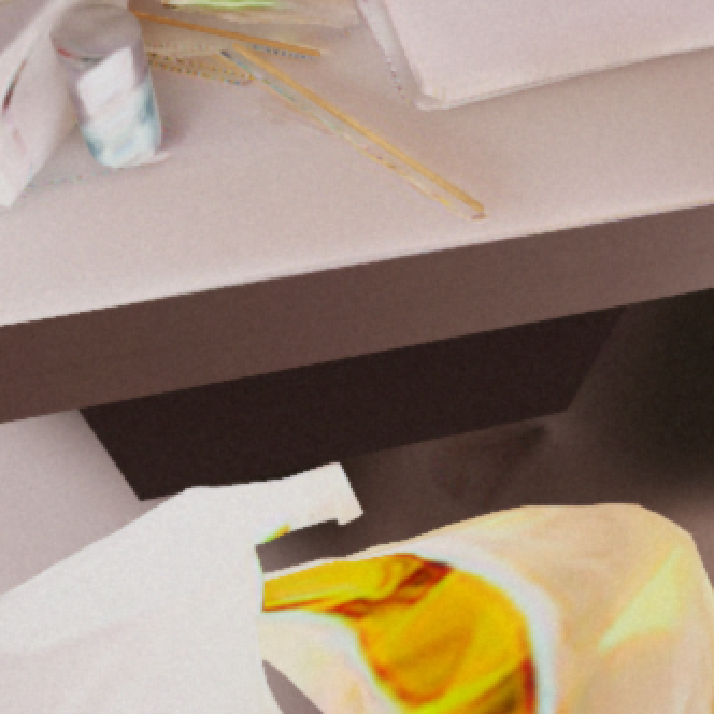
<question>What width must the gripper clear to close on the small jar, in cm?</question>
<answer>around 4.5 centimetres</answer>
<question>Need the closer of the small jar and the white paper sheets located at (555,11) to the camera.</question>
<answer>the small jar</answer>
